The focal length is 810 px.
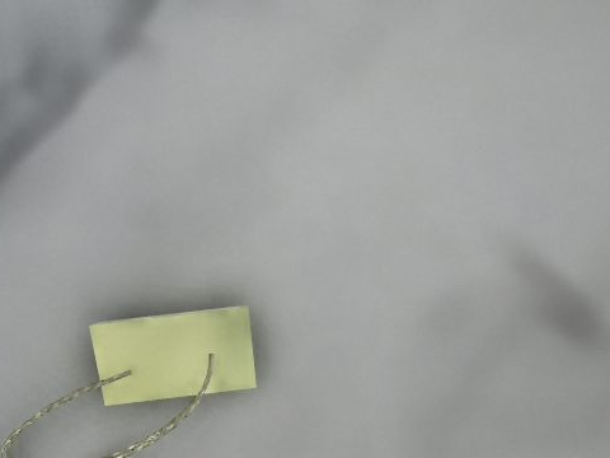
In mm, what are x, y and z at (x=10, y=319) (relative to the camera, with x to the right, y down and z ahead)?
(-67, 21, 183)

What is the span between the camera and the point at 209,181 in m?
0.189

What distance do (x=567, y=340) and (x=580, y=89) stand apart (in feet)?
0.197

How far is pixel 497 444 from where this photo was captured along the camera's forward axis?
0.192 meters

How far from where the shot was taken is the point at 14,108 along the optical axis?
18.6 centimetres

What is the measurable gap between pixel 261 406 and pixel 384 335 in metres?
0.033

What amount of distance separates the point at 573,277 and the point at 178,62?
0.107 meters

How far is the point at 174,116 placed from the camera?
0.620ft

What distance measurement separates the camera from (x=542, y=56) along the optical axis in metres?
0.198

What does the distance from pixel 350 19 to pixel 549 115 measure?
2.09 inches

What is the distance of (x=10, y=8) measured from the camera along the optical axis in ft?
0.613

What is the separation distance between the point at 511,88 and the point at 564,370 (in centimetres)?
6.8

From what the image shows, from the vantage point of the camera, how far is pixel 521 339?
19.4cm

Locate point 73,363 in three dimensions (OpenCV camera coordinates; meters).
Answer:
(-0.053, 0.031, 0.184)

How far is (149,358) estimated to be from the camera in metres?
0.177

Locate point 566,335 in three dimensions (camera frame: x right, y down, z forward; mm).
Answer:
(62, 25, 195)

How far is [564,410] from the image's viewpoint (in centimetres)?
19.4

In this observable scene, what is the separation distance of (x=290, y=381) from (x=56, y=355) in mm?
54
